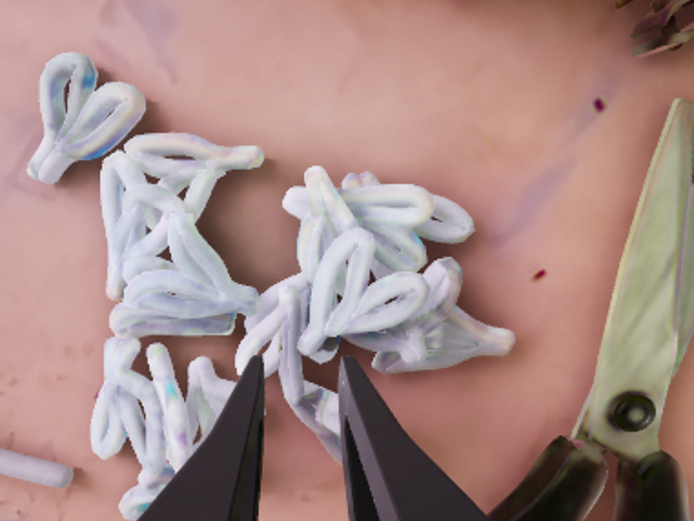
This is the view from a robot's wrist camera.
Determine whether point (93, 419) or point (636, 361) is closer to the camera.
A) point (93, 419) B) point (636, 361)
A
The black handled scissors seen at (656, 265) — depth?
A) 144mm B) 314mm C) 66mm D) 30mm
A
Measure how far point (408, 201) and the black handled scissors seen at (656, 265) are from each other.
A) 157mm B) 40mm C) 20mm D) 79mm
D
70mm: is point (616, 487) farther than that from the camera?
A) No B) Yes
B
